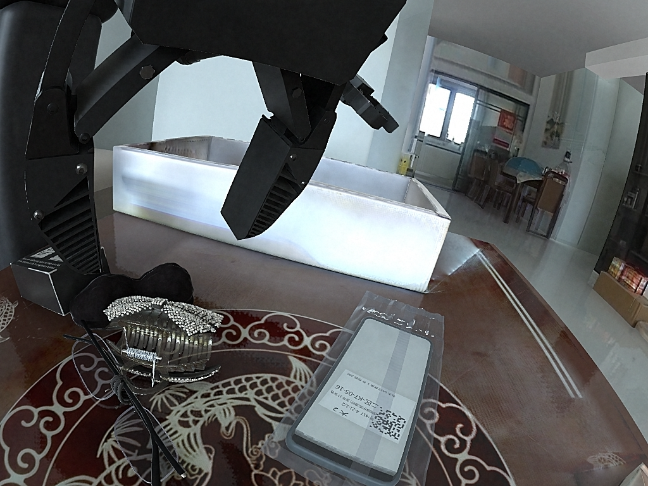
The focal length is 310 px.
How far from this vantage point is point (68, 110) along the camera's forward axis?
61 mm

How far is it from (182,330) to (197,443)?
0.238ft

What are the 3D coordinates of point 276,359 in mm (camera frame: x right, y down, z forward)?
(-39, 94, 238)

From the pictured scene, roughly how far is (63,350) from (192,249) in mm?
221

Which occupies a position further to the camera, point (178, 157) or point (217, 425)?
point (178, 157)

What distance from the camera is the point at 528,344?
0.316m

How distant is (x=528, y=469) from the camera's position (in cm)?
15.5

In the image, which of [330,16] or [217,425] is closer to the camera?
[330,16]

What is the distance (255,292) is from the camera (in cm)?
32.2

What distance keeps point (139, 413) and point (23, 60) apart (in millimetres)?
398

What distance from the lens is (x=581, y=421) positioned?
7.74 inches

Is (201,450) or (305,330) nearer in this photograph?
(201,450)

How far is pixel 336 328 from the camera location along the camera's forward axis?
0.965ft

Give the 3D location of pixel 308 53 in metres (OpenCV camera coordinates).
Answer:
(-0.004, -0.055, 0.079)

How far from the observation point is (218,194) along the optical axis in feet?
1.284

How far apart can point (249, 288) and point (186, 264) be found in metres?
0.084

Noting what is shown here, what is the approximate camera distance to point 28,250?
0.940ft
